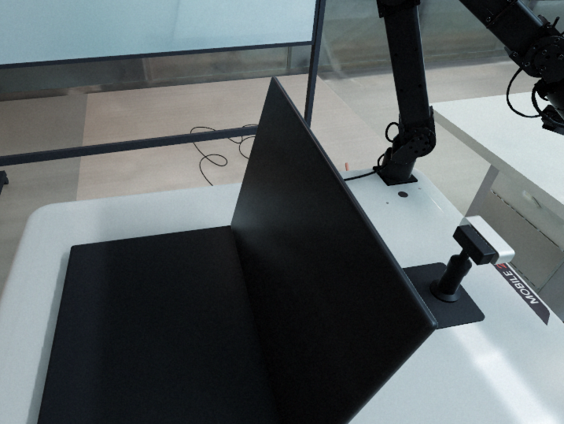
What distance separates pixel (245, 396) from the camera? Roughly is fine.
42 centimetres
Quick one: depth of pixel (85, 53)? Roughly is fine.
147 centimetres
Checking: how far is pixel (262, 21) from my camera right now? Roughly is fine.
163 centimetres
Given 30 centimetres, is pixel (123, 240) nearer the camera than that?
no
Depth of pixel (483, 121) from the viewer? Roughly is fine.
103 centimetres
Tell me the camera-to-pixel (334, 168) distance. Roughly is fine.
34 centimetres
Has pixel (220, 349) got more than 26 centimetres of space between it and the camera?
yes
